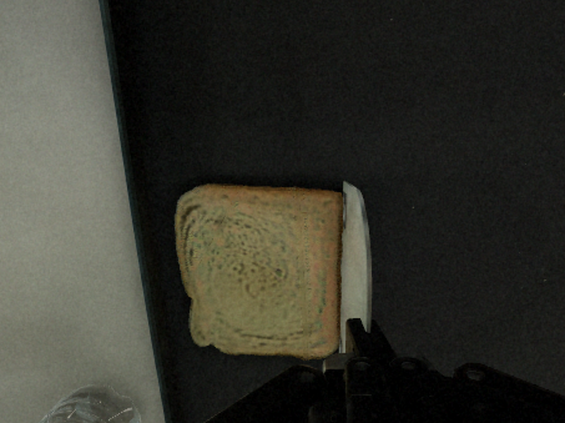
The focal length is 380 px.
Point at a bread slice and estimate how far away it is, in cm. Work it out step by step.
Location: (257, 307)
Edge pixels: (239, 190), (248, 354)
Size in pixels = sqrt((248 - 239)^2 + (354 - 190)^2) = 164 px
Real size ≈ 10.3 cm
Depth = focal length * real size / size in pixels = 380 * 10.3 / 164 = 23.9 cm
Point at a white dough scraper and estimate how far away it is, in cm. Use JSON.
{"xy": [354, 298], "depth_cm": 17.8}
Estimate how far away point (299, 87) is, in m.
0.211
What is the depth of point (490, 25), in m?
0.198
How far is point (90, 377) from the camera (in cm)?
27.4
